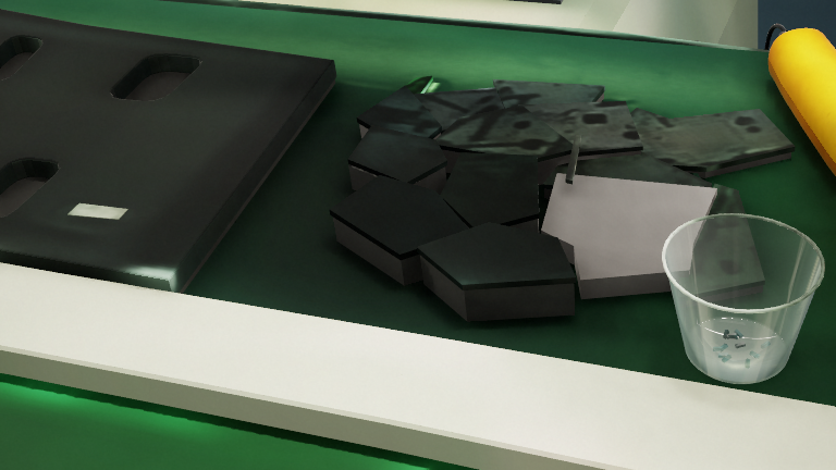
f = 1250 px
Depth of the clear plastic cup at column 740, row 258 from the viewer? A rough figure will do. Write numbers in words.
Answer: Fifty-three centimetres
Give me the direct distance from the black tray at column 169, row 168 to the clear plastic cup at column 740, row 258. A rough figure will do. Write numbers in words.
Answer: Thirty centimetres
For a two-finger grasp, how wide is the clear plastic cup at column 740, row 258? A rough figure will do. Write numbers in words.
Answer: Six centimetres
